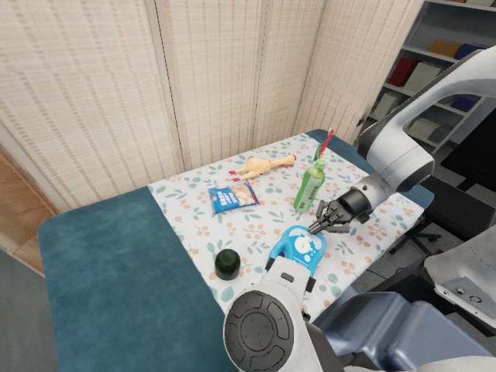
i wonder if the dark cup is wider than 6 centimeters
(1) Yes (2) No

1

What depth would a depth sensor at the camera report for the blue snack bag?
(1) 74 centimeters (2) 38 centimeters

1

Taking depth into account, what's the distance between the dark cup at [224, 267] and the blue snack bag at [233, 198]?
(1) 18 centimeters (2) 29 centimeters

2

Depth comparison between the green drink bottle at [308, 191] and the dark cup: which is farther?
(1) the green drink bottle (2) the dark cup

1

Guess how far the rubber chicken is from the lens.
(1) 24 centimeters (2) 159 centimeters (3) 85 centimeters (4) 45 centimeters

3

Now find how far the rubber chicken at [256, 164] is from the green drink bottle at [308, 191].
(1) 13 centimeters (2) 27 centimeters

2

